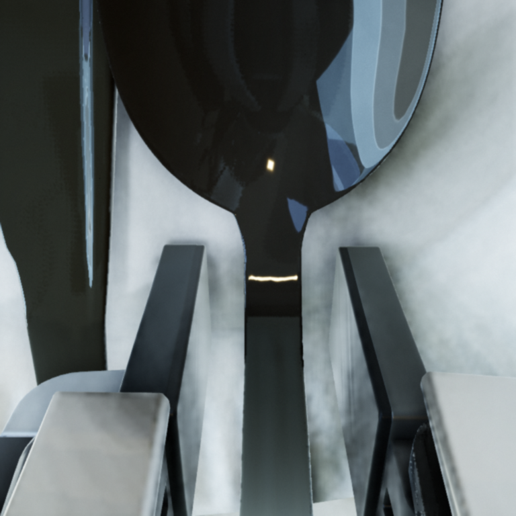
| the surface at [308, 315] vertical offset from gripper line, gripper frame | Down 0.8 centimetres. |
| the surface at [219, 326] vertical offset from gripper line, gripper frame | Down 1.1 centimetres. |
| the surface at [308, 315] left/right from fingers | Right 0.7 centimetres. |
